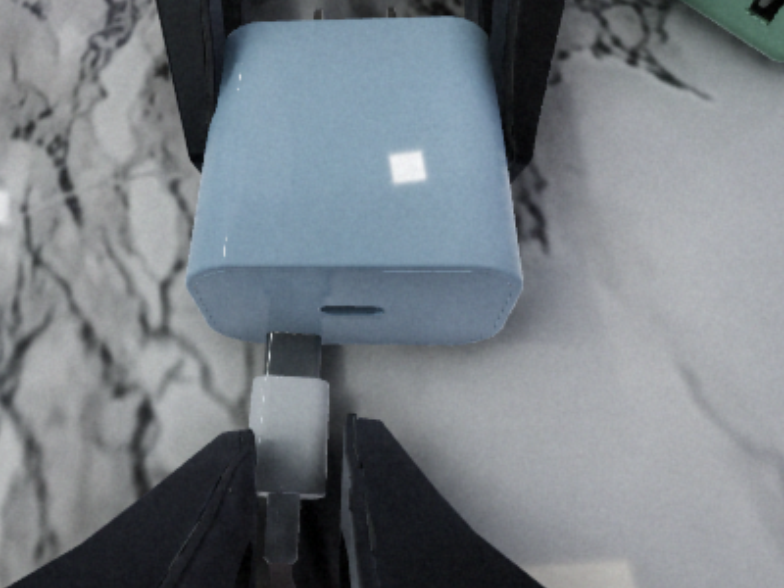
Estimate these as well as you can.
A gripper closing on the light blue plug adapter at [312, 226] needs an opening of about 4.0 cm.
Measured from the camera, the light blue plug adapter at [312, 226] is 7.4 cm away.
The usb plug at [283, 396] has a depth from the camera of 8.4 cm.
